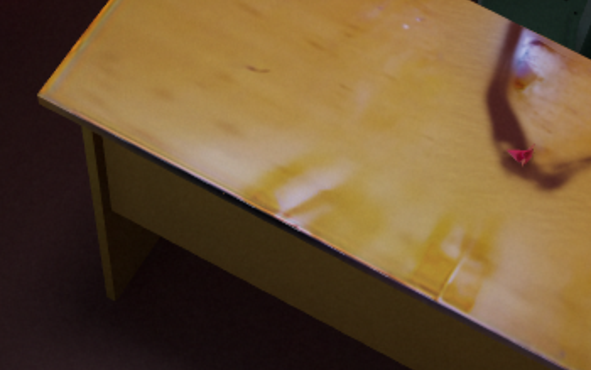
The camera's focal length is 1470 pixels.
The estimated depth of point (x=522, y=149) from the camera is 2.24 metres.
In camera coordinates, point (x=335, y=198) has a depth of 2.18 metres.
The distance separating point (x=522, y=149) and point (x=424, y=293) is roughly 0.29 metres.
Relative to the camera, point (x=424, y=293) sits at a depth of 2.12 metres.
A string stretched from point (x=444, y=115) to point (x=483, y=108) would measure 0.06 metres.
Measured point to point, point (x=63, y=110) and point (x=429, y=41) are 0.58 metres apart.
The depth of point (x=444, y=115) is 2.26 metres.
